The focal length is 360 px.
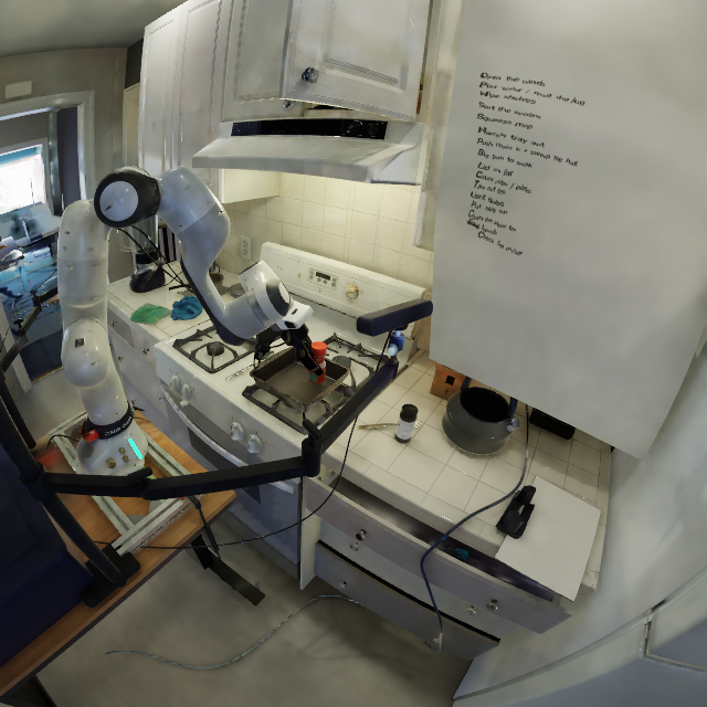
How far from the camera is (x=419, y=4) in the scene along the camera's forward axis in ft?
1.72

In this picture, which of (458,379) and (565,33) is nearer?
(565,33)

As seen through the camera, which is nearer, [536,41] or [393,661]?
[536,41]

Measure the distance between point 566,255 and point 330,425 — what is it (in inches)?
22.83

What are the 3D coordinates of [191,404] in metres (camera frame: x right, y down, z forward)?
(-0.538, 0.171, 1.115)

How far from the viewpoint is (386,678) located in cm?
101.3

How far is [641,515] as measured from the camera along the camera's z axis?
0.57 metres

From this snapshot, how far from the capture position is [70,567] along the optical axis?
0.45 m

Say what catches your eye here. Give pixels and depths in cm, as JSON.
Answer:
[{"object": "blue cloth", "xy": [189, 303], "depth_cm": 140.0}, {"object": "white board", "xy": [559, 521], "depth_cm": 71.3}, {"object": "dark kettle", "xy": [464, 418], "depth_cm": 88.7}, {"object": "deep drawer", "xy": [403, 608], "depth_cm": 102.8}, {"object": "green cloth", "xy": [154, 316], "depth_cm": 134.8}, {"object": "cabinet door", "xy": [151, 139], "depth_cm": 130.5}]

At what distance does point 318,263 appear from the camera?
132.1cm

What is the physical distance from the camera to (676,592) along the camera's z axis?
0.31 m

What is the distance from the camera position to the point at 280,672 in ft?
3.28

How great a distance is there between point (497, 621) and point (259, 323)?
1087 millimetres

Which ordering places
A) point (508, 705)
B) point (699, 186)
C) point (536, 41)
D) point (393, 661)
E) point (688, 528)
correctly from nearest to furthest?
point (688, 528) → point (699, 186) → point (536, 41) → point (508, 705) → point (393, 661)

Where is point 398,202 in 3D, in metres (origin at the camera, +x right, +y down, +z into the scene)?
(0.152, -0.511, 1.150)

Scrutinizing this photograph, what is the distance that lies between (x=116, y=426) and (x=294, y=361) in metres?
0.59

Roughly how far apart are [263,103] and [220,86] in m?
0.26

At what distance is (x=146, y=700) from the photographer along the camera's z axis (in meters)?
0.76
